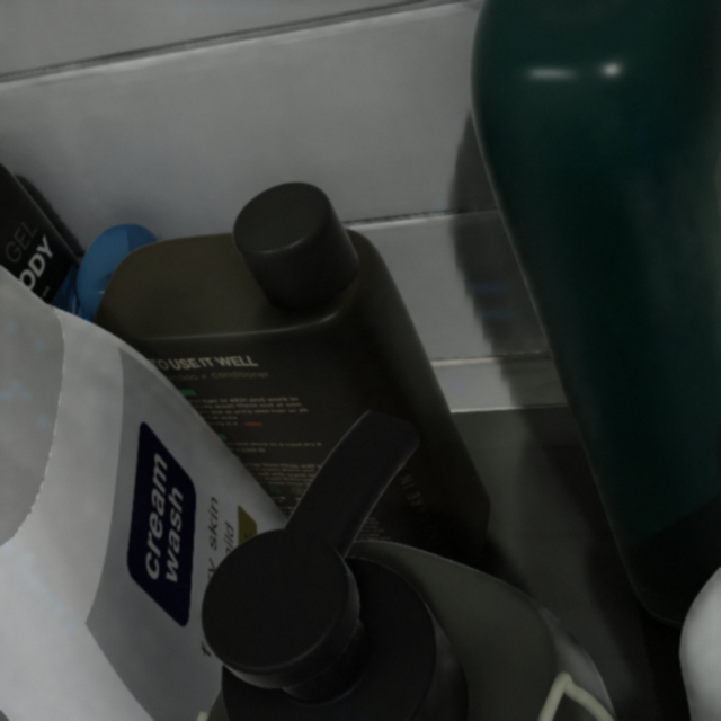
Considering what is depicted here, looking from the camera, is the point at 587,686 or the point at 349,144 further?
the point at 349,144

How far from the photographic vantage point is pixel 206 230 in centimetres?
35.9

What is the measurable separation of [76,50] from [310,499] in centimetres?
19.8

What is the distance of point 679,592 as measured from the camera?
1.050ft

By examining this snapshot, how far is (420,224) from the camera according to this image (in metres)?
0.344

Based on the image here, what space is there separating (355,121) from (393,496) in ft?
0.362

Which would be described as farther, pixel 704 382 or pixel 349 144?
pixel 349 144

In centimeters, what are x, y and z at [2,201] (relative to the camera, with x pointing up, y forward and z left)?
(4.5, 32.1, 10.1)

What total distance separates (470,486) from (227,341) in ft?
0.378

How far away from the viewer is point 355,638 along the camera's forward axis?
15.1cm

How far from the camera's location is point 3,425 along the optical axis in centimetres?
19.6

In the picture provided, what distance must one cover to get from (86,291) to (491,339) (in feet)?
0.447

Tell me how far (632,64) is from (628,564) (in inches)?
7.19

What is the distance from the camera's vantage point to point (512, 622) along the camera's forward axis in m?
0.175

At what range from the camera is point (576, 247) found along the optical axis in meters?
0.206

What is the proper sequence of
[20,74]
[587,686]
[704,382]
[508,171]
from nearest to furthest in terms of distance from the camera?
1. [587,686]
2. [508,171]
3. [704,382]
4. [20,74]

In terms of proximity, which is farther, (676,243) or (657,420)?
(657,420)

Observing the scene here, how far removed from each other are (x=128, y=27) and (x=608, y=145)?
0.158m

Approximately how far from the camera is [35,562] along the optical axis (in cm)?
20.2

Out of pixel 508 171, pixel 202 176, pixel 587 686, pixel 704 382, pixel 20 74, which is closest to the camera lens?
pixel 587 686

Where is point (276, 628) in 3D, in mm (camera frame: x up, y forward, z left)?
(-33, 140, 10)

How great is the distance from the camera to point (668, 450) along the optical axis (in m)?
0.257

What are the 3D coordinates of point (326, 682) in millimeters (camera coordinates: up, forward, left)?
(-42, 149, 5)
